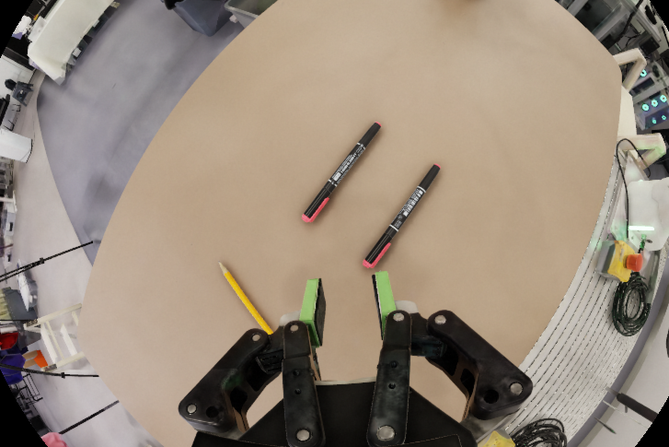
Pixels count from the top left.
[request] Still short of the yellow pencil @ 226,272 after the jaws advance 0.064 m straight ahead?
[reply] yes
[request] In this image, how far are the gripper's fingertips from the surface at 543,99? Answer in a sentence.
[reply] Measured at the fingertips, my distance to the surface at 543,99 is 0.38 m.
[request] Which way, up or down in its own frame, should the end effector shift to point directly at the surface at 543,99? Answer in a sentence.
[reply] To aim directly at the surface at 543,99, the end effector must shift, in its own frame, up.
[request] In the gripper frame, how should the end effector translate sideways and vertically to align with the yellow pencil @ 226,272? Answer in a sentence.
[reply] In the end effector's frame, pointing the fingers straight at the yellow pencil @ 226,272 calls for a shift of 0.14 m left and 0.06 m down.
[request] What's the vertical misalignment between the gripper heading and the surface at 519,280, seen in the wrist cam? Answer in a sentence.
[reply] In the wrist view, the vertical jog that puts the tool tip in line with the surface at 519,280 is 0.07 m down.
